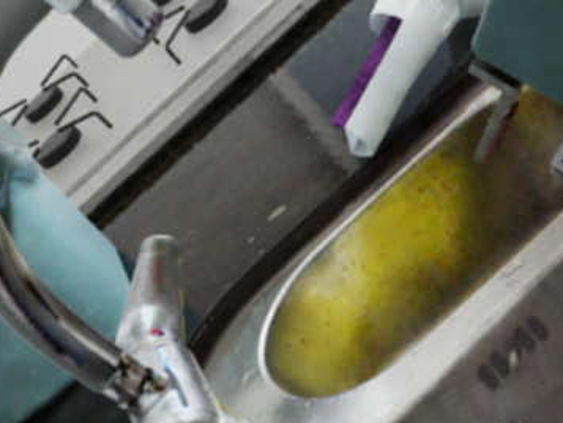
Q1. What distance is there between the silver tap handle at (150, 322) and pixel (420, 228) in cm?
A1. Approximately 24.7 cm

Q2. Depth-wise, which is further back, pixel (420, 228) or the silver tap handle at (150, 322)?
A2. Pixel (420, 228)

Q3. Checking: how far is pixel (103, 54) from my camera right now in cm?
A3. Approximately 154.2 cm

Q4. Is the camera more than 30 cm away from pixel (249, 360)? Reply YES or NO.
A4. YES

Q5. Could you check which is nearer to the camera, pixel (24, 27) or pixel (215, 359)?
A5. Pixel (24, 27)

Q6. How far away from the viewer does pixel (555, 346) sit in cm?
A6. Approximately 55.8 cm

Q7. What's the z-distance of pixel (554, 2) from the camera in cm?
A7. Approximately 39.5 cm

